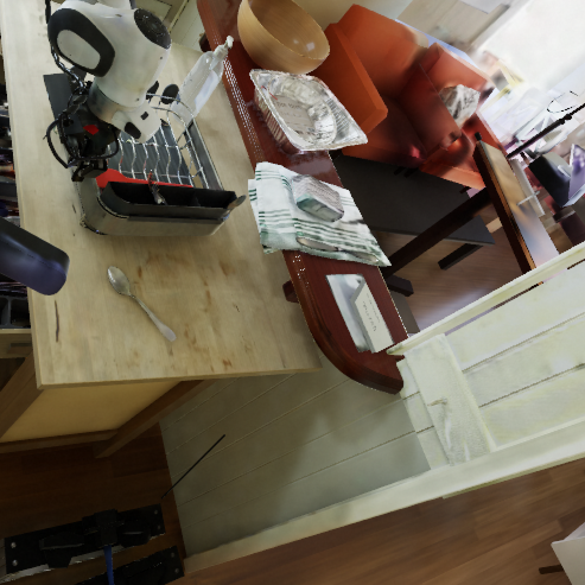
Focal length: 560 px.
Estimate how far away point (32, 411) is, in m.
1.37
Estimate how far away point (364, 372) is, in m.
1.16
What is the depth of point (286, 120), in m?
1.49
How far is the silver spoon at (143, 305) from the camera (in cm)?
112.6
